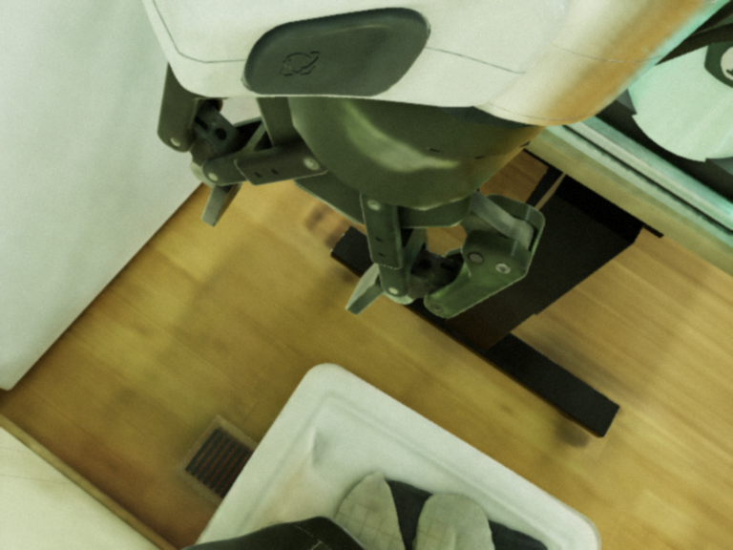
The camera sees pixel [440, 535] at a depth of 1.079 meters.
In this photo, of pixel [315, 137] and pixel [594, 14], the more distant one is pixel [315, 137].
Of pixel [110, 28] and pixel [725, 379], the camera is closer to pixel [110, 28].
